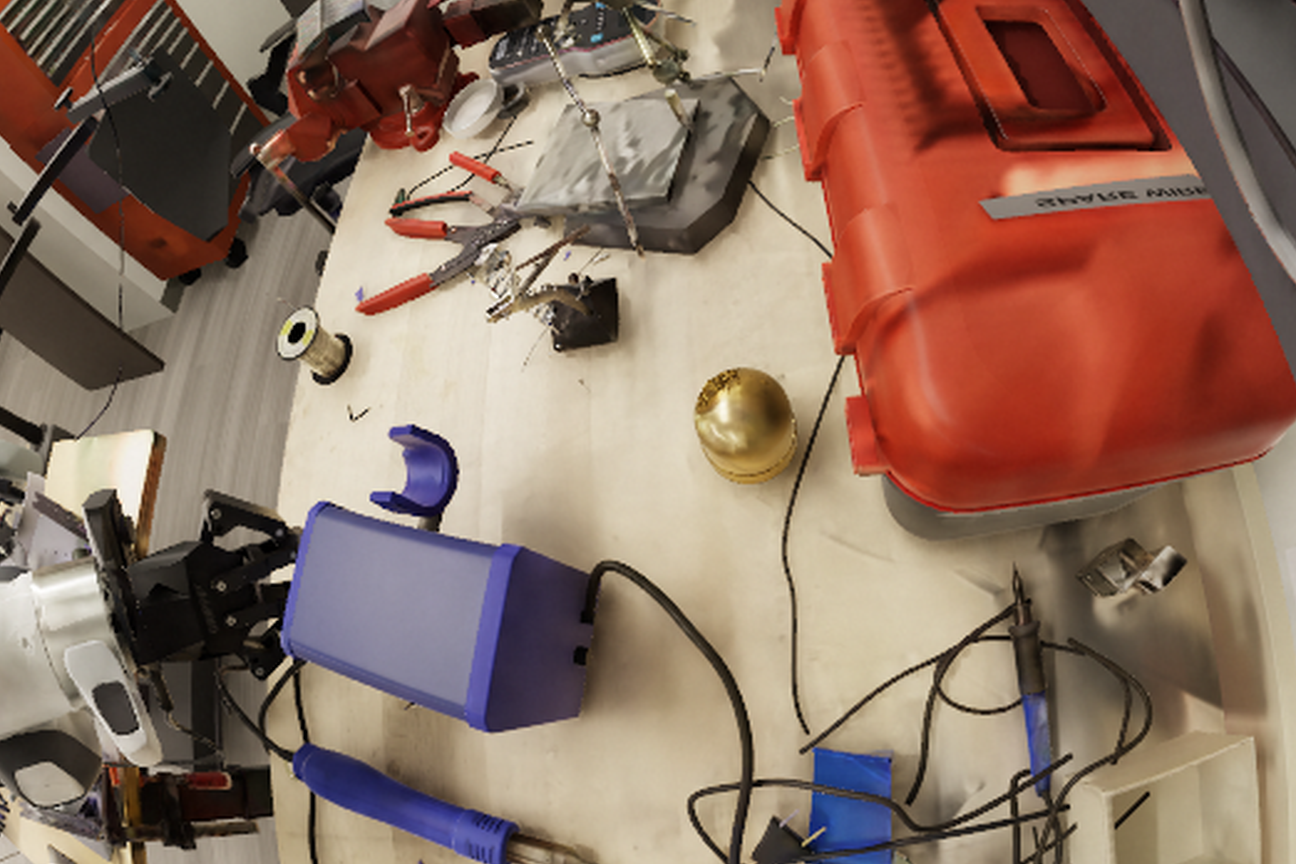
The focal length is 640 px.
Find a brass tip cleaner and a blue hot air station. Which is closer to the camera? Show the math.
Brass tip cleaner: pixel (763, 438), depth ≈ 38.7 cm
Blue hot air station: pixel (475, 629), depth ≈ 27.9 cm
Comparison: 27.9 < 38.7
Answer: blue hot air station
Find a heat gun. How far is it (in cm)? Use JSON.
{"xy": [440, 828], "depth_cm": 31.6}
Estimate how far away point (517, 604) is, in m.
0.296
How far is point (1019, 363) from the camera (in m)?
0.221
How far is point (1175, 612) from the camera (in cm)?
35.7
